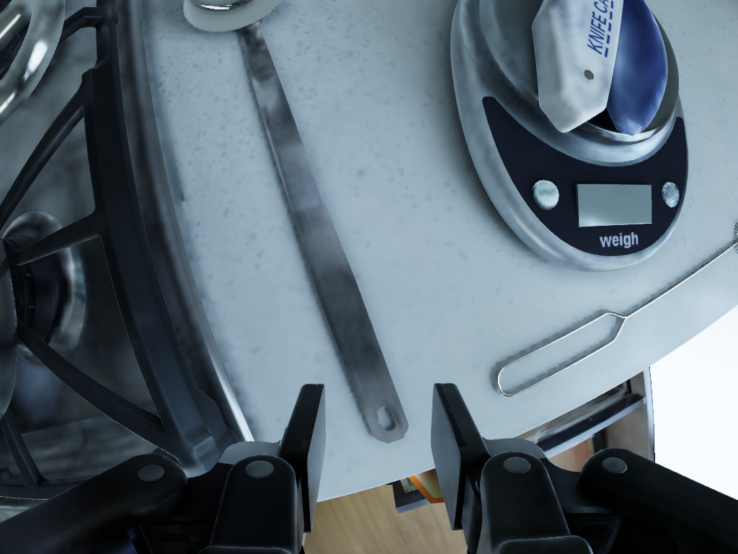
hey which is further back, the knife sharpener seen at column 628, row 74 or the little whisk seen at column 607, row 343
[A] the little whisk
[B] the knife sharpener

A

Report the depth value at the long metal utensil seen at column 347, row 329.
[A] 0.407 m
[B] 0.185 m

B

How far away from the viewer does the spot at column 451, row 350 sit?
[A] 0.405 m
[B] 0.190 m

B

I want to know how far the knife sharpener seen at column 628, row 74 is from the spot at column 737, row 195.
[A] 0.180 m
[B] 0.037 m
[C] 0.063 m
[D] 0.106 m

A

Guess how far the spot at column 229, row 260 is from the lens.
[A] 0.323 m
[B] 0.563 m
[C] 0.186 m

C

